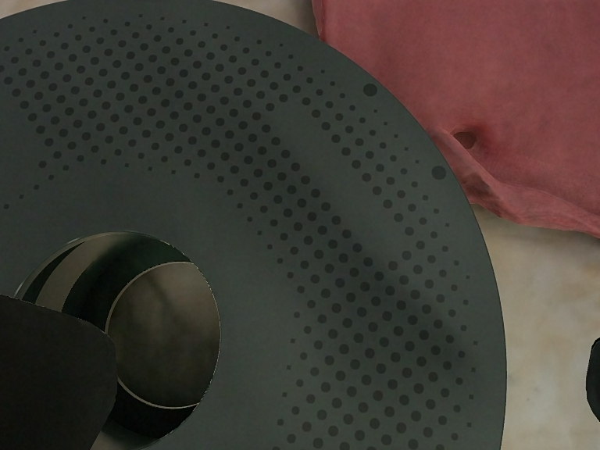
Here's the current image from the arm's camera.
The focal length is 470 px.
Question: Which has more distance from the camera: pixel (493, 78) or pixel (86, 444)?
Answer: pixel (493, 78)

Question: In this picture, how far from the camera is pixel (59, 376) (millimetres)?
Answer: 67

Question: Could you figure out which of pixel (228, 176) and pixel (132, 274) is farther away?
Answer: pixel (132, 274)

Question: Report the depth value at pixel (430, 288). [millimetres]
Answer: 121

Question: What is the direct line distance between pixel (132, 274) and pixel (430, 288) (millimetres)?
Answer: 119

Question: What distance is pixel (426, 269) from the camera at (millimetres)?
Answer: 122

